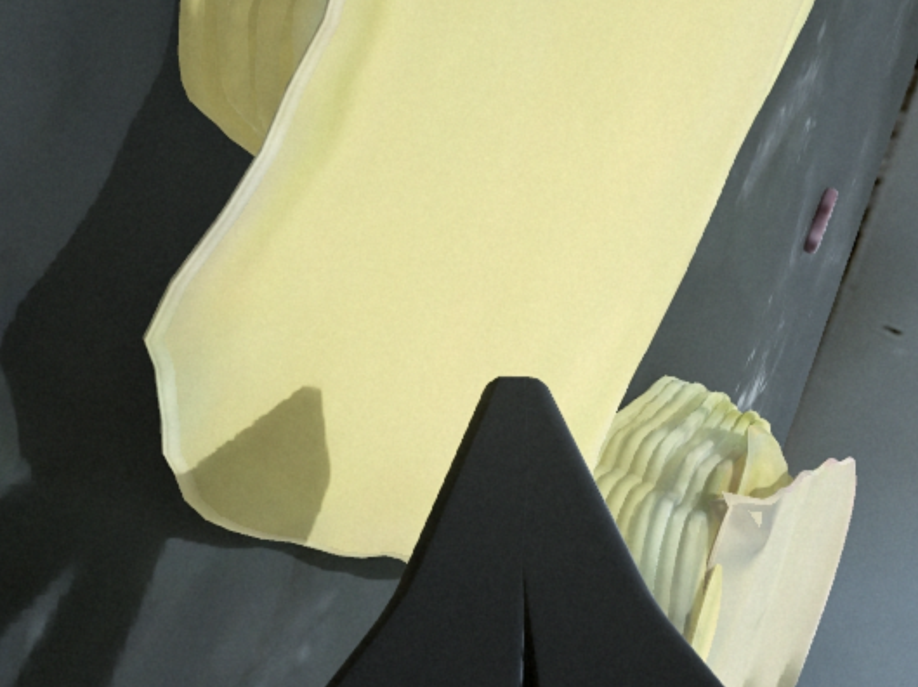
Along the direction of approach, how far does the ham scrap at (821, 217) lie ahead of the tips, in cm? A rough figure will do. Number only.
25
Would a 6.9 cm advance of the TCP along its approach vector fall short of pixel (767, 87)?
Yes.
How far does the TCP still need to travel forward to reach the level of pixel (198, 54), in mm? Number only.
28
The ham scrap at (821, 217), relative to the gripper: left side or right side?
right
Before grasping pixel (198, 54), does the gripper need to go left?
Yes.
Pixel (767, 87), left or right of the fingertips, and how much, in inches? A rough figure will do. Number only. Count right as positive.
2
